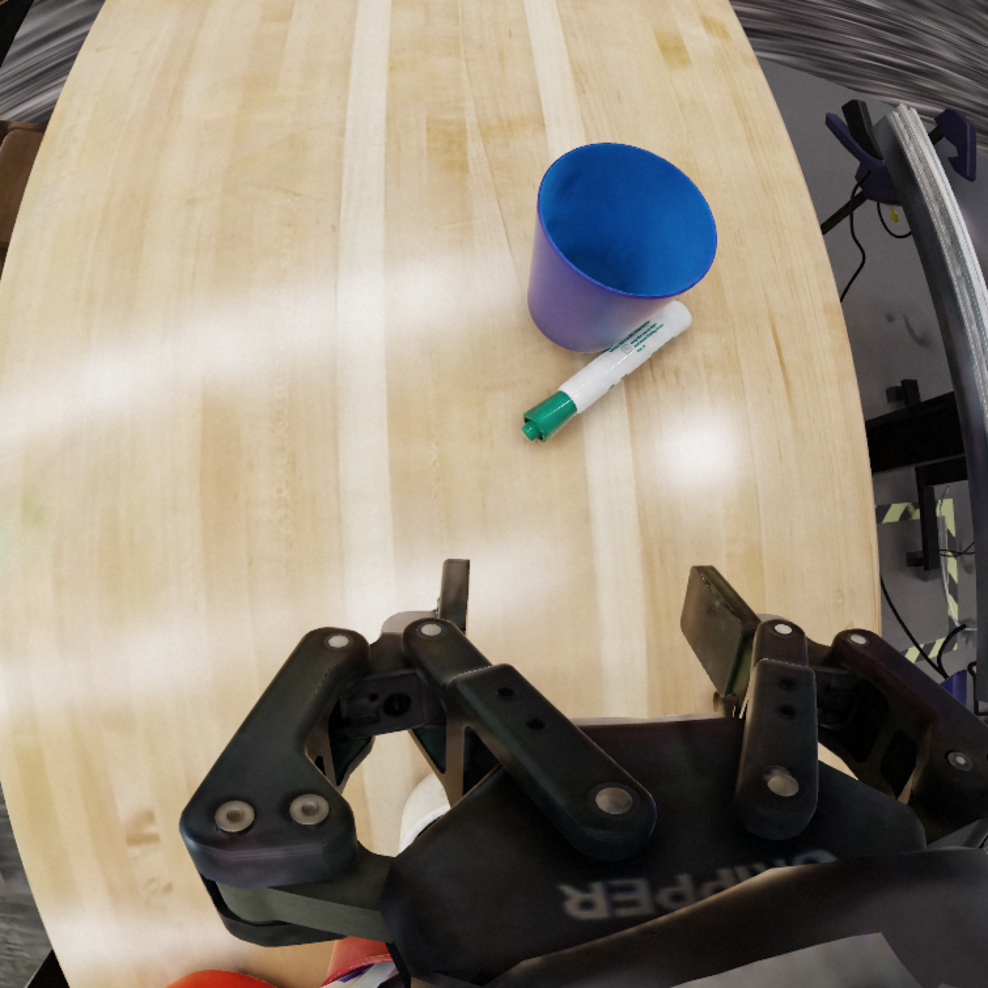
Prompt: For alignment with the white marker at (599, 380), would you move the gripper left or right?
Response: Easy: right.

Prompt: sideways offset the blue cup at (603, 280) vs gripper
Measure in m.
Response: Roughly 0.045 meters right.

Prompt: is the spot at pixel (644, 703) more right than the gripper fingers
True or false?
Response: true

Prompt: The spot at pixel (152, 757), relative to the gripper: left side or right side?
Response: Left, as far as I can tell.

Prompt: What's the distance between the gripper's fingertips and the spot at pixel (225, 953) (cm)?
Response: 33.1 centimeters in a straight line.

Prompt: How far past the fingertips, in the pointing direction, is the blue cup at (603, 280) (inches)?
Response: Still 7.3 inches.

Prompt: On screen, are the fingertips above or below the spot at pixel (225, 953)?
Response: The fingertips appear above the spot at pixel (225, 953) in the picture.

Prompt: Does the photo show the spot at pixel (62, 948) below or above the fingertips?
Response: The spot at pixel (62, 948) appears below the fingertips in the photo.

